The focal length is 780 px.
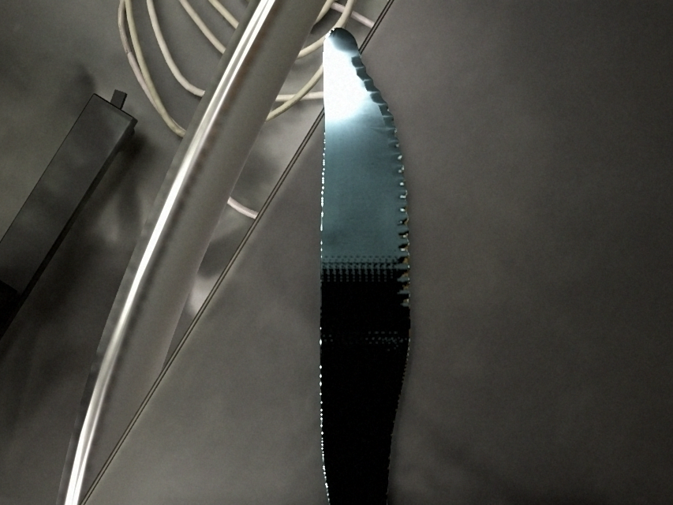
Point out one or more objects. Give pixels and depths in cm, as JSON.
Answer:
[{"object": "dishwasher door", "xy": [127, 375], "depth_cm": 24.8}, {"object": "knife", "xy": [355, 160], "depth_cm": 16.3}]

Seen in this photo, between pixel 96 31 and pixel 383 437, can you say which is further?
pixel 96 31

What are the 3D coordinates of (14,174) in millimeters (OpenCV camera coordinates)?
(-431, -104, 1049)

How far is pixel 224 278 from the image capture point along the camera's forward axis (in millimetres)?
165

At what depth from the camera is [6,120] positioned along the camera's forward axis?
1052 millimetres

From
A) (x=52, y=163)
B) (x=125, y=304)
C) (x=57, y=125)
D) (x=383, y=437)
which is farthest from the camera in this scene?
(x=57, y=125)

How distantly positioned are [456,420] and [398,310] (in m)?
0.026

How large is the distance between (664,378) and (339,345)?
2.63 inches

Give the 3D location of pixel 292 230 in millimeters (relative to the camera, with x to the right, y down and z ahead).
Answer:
(-9, -5, 165)

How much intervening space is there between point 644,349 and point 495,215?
1.61 inches

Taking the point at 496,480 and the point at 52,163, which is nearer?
the point at 496,480

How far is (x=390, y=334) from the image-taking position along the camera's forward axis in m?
0.161

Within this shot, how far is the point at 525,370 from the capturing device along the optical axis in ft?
0.531

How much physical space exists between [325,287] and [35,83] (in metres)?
1.005

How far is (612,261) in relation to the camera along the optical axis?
0.162 m

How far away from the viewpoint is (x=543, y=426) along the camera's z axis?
0.530 feet

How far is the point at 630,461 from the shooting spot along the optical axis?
0.161 meters

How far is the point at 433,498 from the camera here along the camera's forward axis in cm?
16.2
